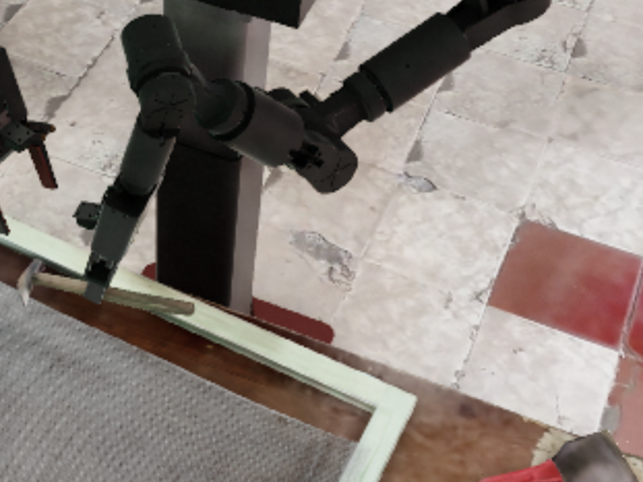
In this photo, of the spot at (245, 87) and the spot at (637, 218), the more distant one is the spot at (637, 218).
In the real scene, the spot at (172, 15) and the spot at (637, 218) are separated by 1.65 m, point to point.
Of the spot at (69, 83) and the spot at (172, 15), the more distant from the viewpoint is the spot at (69, 83).
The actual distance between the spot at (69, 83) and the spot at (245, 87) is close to 2.00 m.
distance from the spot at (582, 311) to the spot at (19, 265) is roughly 1.56 m
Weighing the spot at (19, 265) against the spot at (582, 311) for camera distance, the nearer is the spot at (19, 265).
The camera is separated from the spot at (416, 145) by 3.17 m.
